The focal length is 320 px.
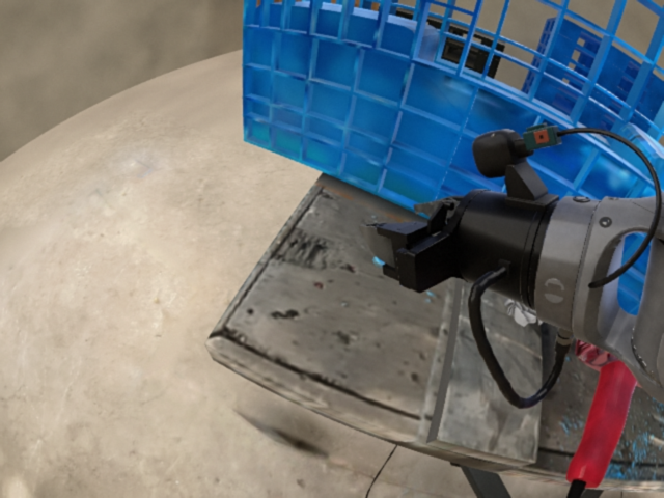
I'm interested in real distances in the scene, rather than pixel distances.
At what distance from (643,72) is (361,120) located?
37.2cm

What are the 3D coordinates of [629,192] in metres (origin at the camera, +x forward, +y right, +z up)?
(0.218, 0.298, 0.057)

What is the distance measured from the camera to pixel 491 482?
696 mm

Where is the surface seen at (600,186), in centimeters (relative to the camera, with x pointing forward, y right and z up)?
(23.7, 27.0, 6.3)

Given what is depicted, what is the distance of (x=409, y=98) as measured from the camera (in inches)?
11.61

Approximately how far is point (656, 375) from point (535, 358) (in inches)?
6.75

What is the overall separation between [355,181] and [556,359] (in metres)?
0.293

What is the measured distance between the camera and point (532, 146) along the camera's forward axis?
14.9 cm

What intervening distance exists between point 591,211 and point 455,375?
16.7cm

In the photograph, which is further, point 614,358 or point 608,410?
point 614,358

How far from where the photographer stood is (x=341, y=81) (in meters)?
0.315

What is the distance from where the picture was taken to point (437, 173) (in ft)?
1.097

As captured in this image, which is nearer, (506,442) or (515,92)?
(506,442)

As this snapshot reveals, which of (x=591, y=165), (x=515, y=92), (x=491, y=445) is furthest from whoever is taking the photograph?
(x=515, y=92)

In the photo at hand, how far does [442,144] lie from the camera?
0.310 metres

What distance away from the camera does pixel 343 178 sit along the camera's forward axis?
385 mm

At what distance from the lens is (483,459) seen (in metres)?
0.202
